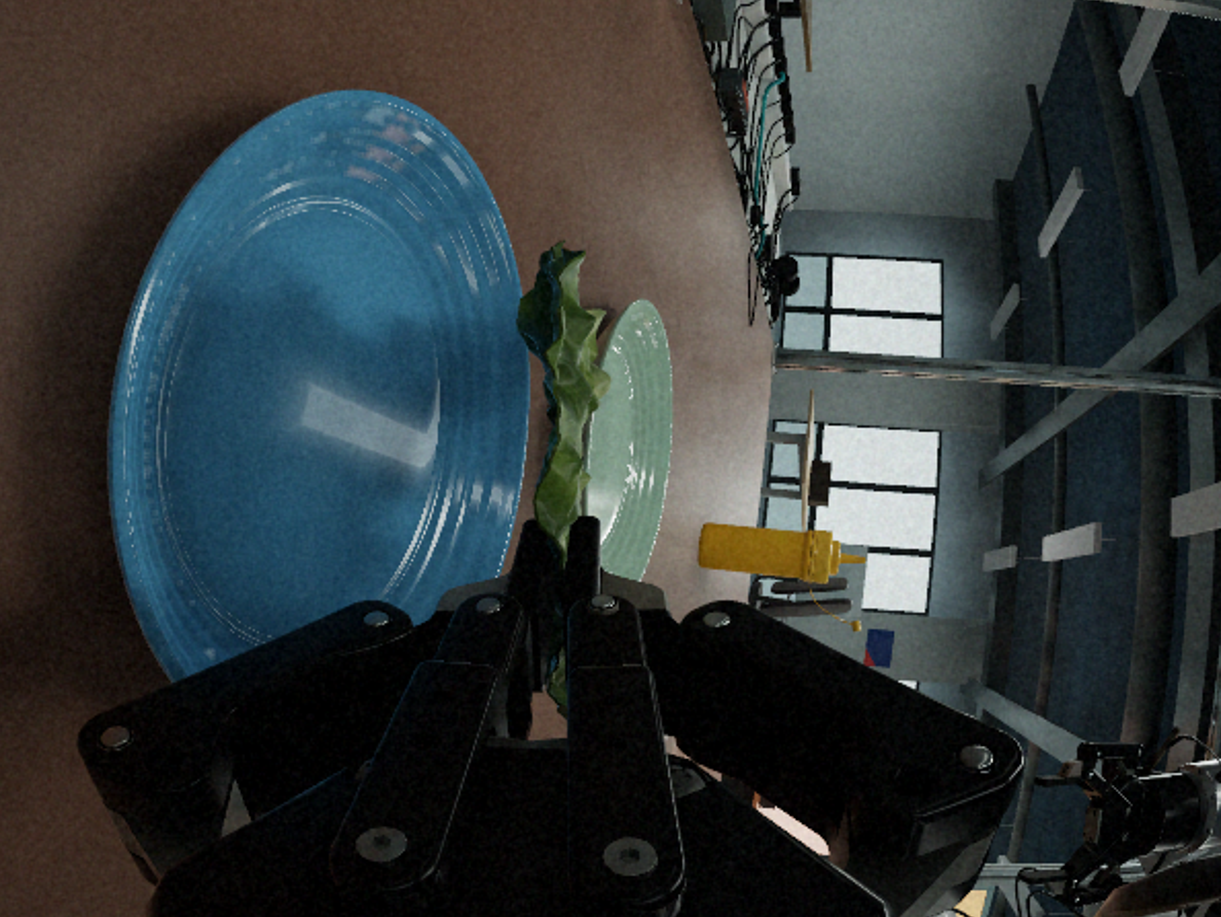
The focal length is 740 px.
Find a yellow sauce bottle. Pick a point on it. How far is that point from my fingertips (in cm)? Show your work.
Where the fingertips would meet: at (563, 557), depth ≈ 16.4 cm
Yellow sauce bottle: at (728, 545), depth ≈ 87.7 cm
Forward = object depth - fingertip depth = 87.7 - 16.4 = 71.3 cm
Right of the fingertips ≈ 14.9 cm
Down from the fingertips ≈ 16.7 cm
Distance = √(forward² + right² + down²) = √(71.3² + 14.9² + 16.7²) = 74.7 cm
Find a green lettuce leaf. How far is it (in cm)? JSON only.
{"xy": [570, 340], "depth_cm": 15.2}
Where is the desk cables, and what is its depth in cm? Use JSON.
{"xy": [773, 21], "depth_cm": 113.7}
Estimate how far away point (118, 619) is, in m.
0.14
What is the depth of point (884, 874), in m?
0.07
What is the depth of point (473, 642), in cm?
10.7
